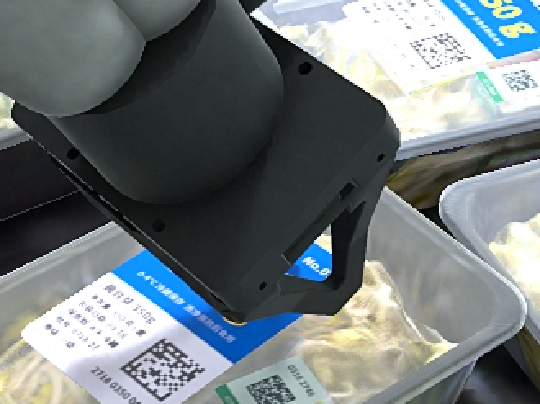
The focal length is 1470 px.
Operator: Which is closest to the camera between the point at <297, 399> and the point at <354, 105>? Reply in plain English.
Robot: The closer one is the point at <354, 105>.
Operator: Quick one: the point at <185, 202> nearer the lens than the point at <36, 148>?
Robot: Yes
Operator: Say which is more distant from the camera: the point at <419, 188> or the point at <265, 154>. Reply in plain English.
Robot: The point at <419, 188> is the farther one.
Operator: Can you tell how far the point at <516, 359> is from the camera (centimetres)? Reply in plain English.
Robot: Roughly 53.5cm.
